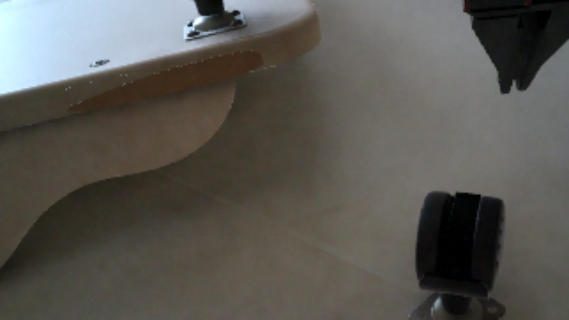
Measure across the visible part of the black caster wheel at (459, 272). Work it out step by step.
Real size: about 3.5 cm
Edges: (415, 268), (497, 276)
Size in pixels = sqrt((497 - 415)^2 + (276 - 268)^2) = 82 px
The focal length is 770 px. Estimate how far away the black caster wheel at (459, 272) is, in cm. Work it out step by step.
Distance from the camera = focal length * real size / size in pixels = 770 * 3.5 / 82 = 32.9 cm
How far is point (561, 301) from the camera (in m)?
0.358
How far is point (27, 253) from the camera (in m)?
0.439
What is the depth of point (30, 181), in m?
0.401
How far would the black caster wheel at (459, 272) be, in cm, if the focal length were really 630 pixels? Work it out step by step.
Distance from the camera = focal length * real size / size in pixels = 630 * 3.5 / 82 = 26.9 cm
